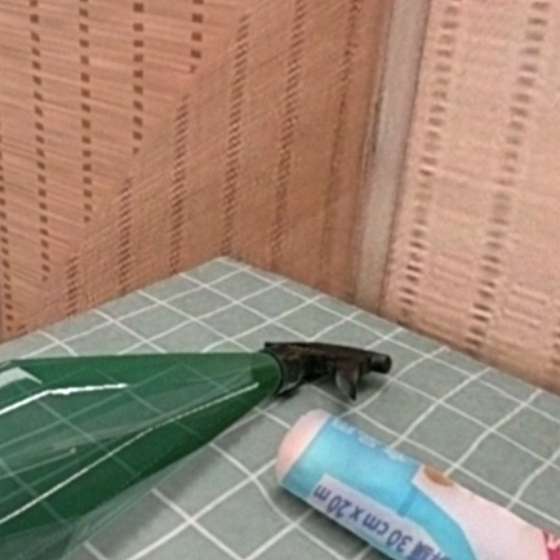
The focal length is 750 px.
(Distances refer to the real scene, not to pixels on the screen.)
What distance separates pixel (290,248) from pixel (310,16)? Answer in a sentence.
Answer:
Measured point to point, pixel (290,248) and pixel (310,16) are 8.0 inches apart.
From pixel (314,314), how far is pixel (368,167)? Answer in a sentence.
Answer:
The distance from pixel (314,314) to pixel (368,167) is 5.0 inches.
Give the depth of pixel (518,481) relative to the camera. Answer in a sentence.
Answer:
Pixel (518,481) appears at a camera distance of 17.6 inches.
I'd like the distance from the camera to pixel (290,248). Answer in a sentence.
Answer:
Along the camera's viewing axis, pixel (290,248) is 26.7 inches out.
